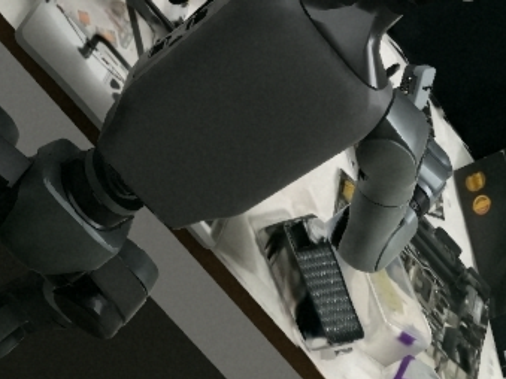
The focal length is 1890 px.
max dimension of the black screwdriver bit case	0.17 meters
